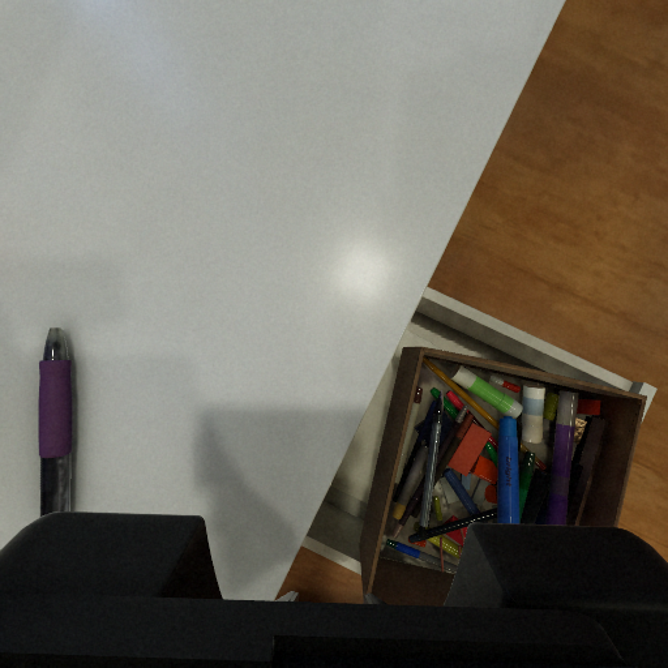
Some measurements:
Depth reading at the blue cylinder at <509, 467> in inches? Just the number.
16.0
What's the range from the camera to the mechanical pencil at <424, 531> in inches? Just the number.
16.2
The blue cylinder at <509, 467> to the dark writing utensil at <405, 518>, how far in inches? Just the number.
4.7
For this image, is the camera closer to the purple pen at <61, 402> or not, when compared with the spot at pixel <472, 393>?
Yes
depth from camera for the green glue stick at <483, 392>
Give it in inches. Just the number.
16.7
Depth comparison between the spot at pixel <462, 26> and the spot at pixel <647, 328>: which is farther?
spot at pixel <647, 328>
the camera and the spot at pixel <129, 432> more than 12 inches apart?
No
